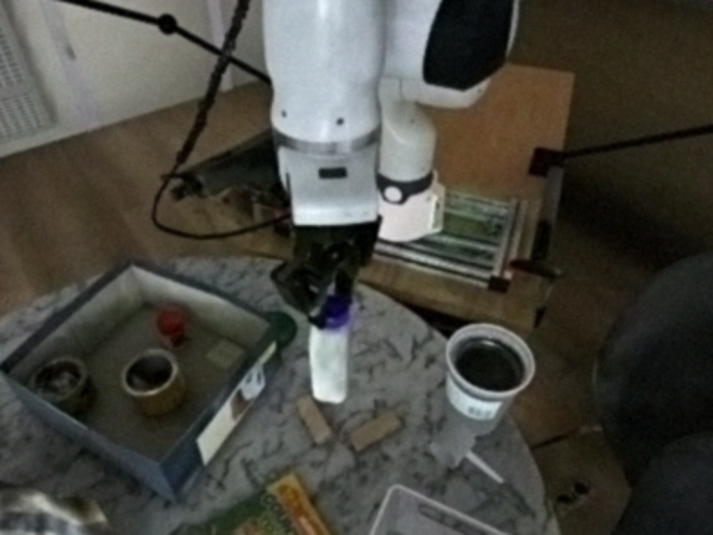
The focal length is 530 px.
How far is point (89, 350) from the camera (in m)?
0.902
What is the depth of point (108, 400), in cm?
83.9
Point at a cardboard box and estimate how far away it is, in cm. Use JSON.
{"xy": [128, 438], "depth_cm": 79.1}
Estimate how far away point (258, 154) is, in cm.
46.7
